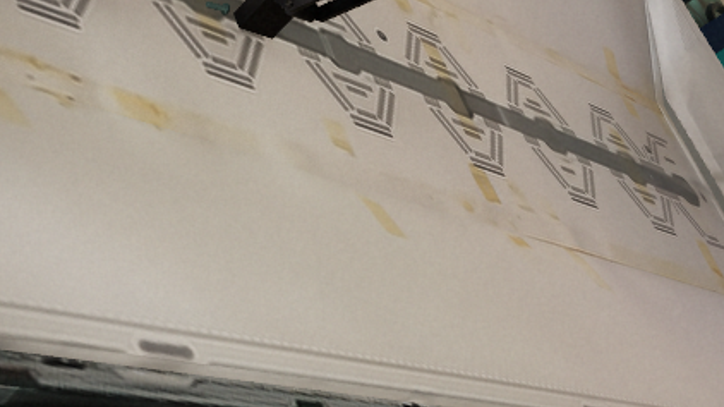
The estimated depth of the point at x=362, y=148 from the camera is 57.7 cm.
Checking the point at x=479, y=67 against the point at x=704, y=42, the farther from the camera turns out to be the point at x=704, y=42.
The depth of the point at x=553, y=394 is 49.4 cm.
